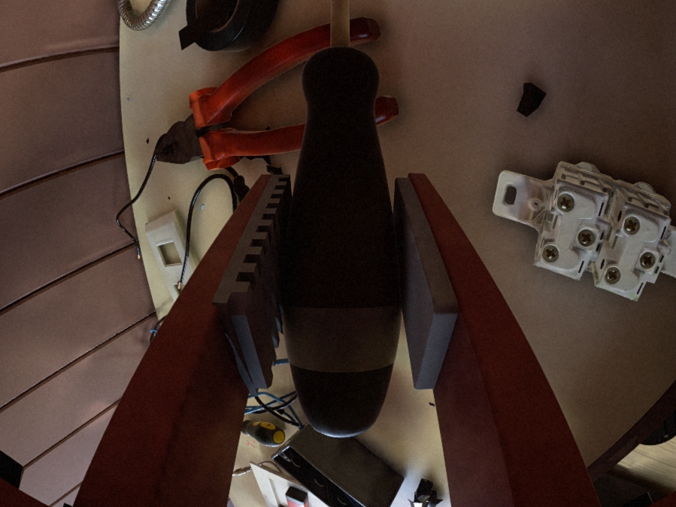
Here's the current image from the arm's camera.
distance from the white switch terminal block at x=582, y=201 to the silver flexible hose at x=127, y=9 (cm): 36.1
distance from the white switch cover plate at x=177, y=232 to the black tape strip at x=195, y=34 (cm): 17.5
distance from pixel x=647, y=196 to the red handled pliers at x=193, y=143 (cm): 24.8
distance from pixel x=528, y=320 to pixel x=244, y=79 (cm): 19.0
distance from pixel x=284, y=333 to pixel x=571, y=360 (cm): 15.4
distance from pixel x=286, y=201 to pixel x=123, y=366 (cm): 47.3
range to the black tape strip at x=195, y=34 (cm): 15.9
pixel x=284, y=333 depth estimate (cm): 6.5
